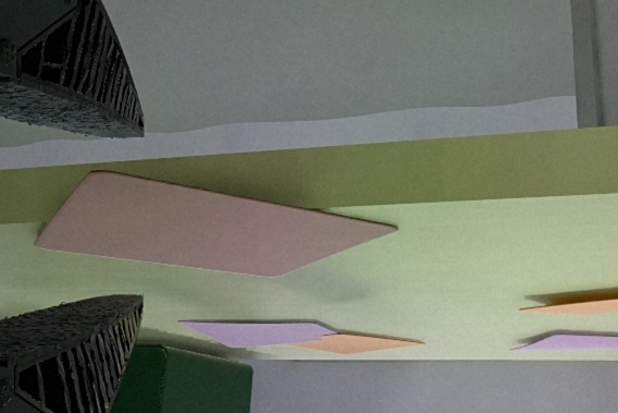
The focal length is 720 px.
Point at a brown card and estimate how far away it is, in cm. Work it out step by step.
Location: (170, 215)
Opposite edges: (59, 208), (359, 245)
Size in pixels = √((359 - 59)² + (245 - 208)²) = 302 px
Actual size ≈ 9.8 cm
Distance from the camera = focal length · actual size / size in pixels = 720 · 9.8 / 302 = 23.4 cm
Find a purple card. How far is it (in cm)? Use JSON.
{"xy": [545, 344], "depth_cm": 53.9}
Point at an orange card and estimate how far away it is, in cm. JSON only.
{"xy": [332, 341], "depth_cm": 57.7}
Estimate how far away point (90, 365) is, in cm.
15.1
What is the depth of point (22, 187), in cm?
25.0
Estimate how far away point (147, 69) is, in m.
1.772
